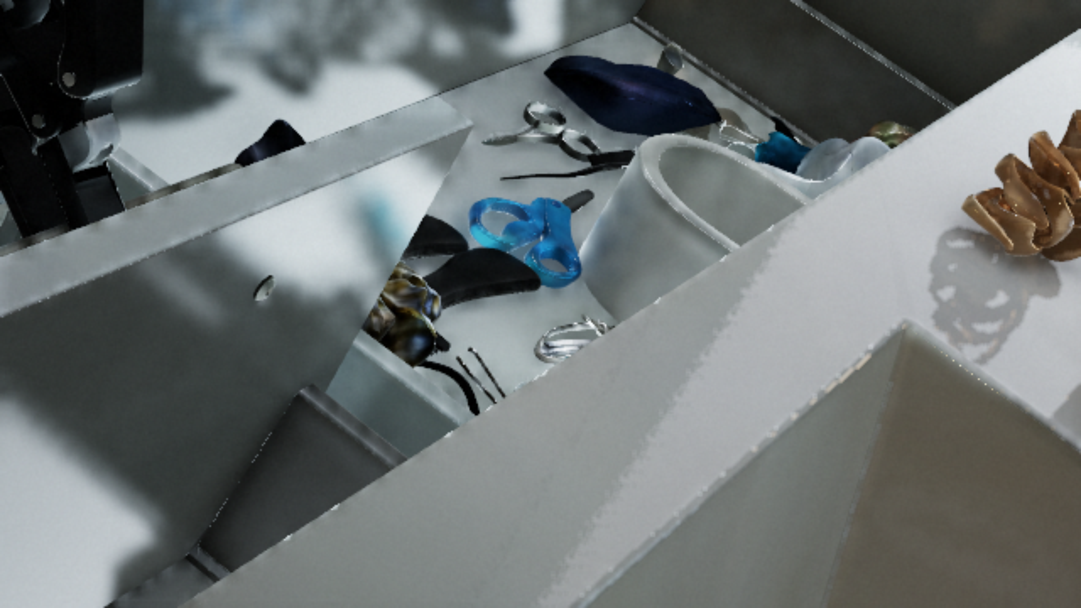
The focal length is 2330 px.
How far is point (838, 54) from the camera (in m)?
1.52
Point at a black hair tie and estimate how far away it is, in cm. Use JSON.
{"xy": [468, 397], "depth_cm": 105.9}
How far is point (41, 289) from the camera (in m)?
0.63
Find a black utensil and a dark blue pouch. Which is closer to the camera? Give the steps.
Black utensil: pixel (455, 284), depth ≈ 112.7 cm
Dark blue pouch: pixel (607, 98), depth ≈ 136.8 cm
Comparison: 112.7 < 136.8
Closer: black utensil
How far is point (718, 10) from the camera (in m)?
1.54
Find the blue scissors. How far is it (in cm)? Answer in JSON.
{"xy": [529, 227], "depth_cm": 121.3}
